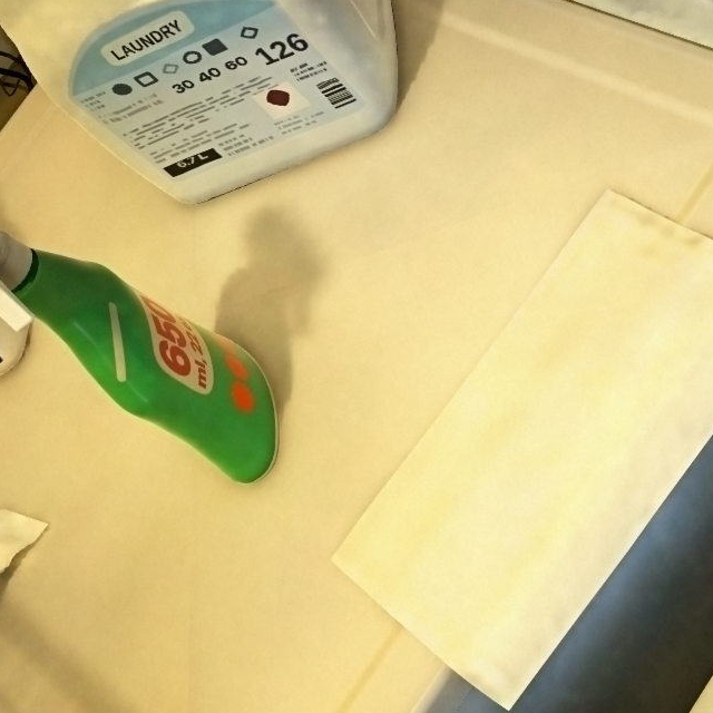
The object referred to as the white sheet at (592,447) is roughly 11 in long.
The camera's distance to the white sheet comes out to 28 in.
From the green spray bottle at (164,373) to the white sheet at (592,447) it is 10 in.
